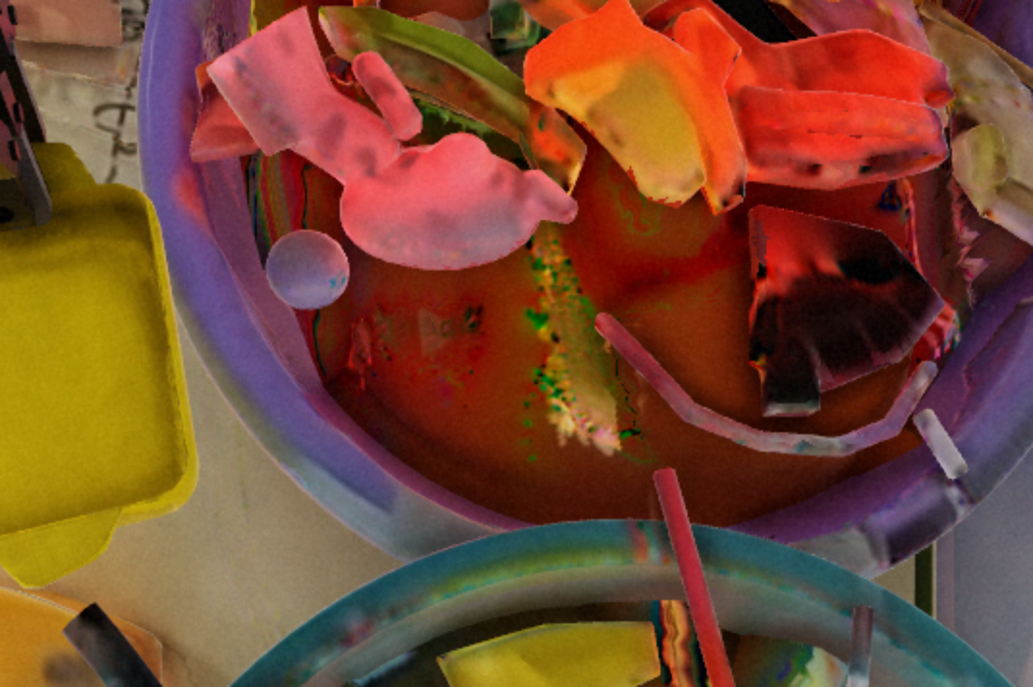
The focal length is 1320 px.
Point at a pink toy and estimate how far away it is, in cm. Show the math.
Location: (452, 184)
Edge pixels: (228, 50), (510, 252)
Apparent size = √((510 - 228)² + (252 - 50)²) = 347 px
True size ≈ 10.4 cm
Depth = focal length × true size / apparent size = 1320 × 10.4 / 347 = 39.6 cm
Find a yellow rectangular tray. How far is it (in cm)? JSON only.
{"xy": [62, 340], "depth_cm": 36.0}
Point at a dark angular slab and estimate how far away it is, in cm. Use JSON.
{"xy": [875, 309], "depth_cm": 43.9}
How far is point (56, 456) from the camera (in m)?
0.35
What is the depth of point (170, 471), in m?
0.35
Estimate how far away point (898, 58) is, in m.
0.42
